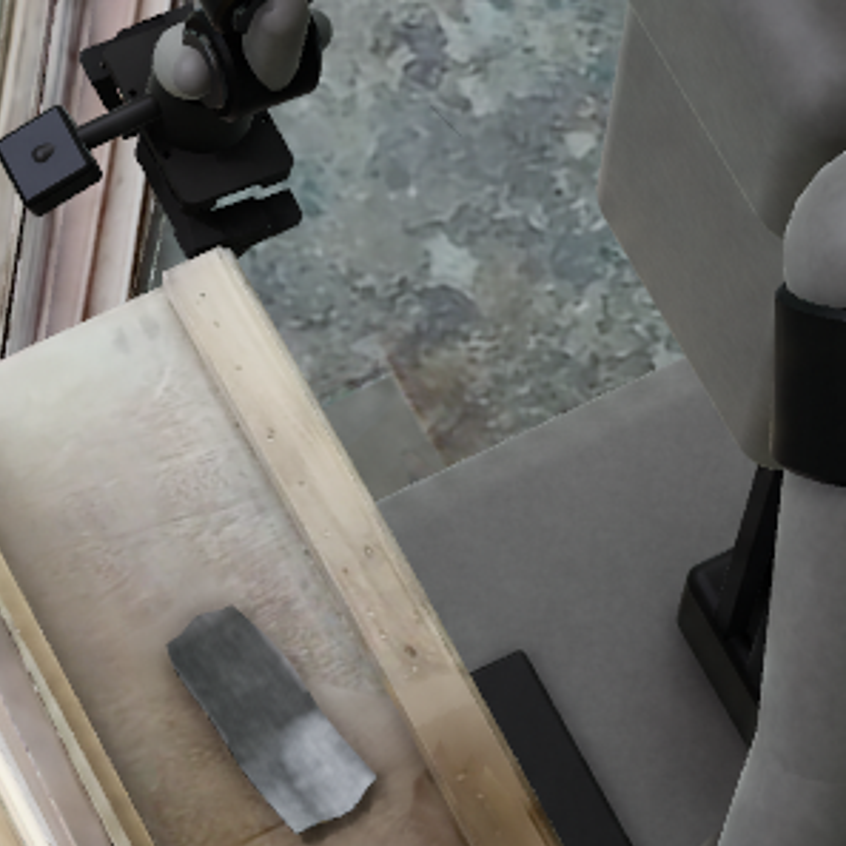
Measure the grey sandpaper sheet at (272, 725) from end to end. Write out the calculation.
Real size ≈ 11.6 cm
Edges: (193, 620), (341, 816)
Size in the image = √((341 − 193)² + (816 − 620)²) = 246 px
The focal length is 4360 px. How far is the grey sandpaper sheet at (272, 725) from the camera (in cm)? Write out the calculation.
Distance from the camera = focal length × real size ÷ size in the image = 4360 × 11.6 ÷ 246 = 205.6 cm
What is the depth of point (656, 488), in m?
2.702
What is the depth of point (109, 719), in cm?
201.7
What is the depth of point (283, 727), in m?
2.008
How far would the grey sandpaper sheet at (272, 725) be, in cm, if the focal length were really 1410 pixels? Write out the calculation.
Distance from the camera = focal length × real size ÷ size in the image = 1410 × 11.6 ÷ 246 = 66.5 cm
